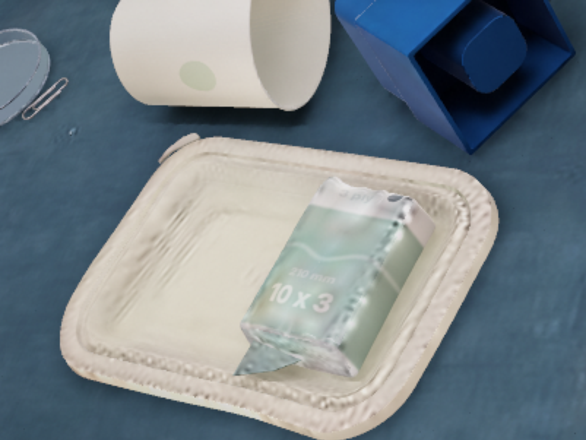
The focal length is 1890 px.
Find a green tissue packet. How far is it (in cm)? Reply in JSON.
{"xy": [344, 282], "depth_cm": 72.0}
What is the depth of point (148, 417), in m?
0.75
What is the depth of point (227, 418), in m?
0.74
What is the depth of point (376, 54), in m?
0.76
